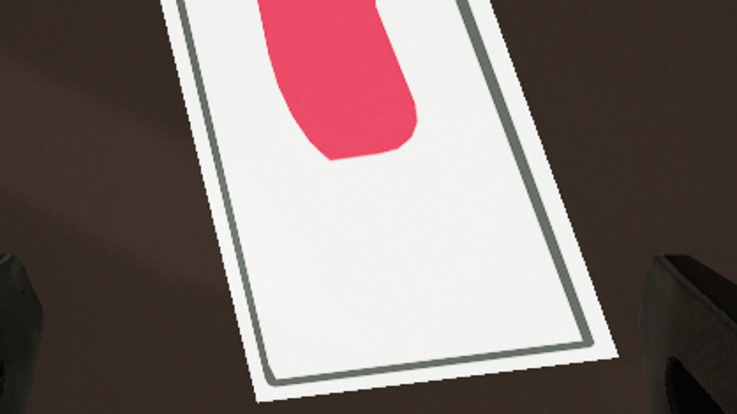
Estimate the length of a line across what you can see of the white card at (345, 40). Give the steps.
True span ~ 4.3 cm
Edges: (180, 80), (491, 5)
Apparent span = sqrt((491 - 180)**2 + (80 - 5)**2) = 320 px
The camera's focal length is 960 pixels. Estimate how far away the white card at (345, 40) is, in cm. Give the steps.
Depth = focal length * true span / apparent span = 960 * 4.3 / 320 = 12.9 cm
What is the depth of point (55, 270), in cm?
14.3
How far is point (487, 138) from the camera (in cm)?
13.2
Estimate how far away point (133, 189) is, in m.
0.14
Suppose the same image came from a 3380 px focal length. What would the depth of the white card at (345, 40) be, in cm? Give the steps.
Depth = focal length * true span / apparent span = 3380 * 4.3 / 320 = 45.4 cm
